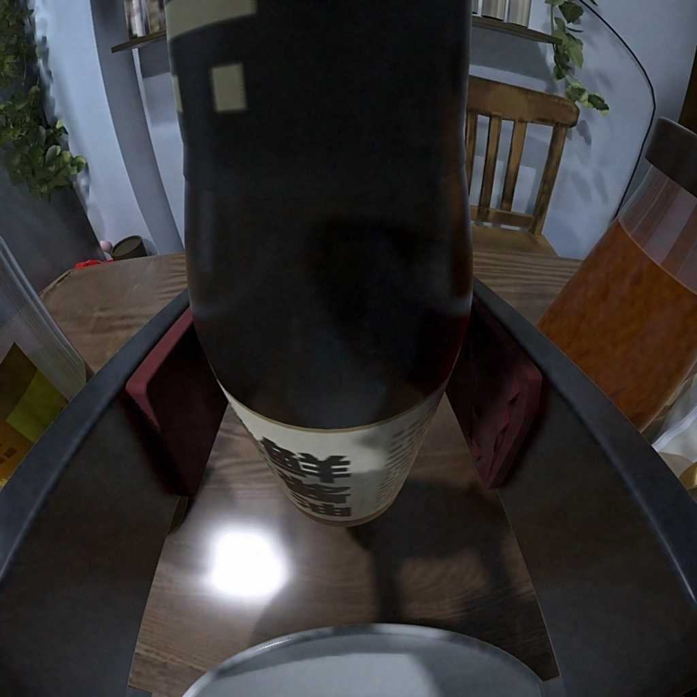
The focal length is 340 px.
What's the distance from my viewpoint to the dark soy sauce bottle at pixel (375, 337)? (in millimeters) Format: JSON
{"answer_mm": 33}
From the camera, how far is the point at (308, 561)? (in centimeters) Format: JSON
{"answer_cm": 15.1}
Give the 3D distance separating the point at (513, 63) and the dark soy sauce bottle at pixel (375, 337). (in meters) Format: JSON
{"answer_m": 1.235}
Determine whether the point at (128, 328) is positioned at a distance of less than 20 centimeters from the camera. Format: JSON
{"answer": false}
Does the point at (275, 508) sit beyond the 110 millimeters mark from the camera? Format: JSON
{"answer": true}
